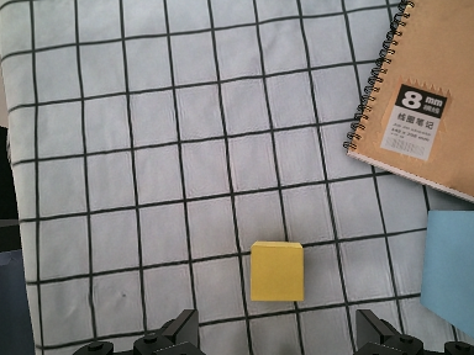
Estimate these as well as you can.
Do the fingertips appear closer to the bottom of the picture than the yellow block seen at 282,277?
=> Yes.
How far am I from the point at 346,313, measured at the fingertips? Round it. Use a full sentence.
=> Measured at the fingertips, my distance to the point at 346,313 is 3 in.
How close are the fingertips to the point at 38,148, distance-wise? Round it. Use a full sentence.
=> Distance from the claw tips to the point at 38,148 is estimated at 9 in.
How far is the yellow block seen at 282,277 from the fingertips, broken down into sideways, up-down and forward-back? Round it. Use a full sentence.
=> Getting the fingertips onto the yellow block seen at 282,277 requires moving 0 in to the right, 1 in up and 1 in forward.
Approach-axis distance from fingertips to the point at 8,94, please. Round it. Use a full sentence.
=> The axial distance from the jaws to the point at 8,94 is 3 in.
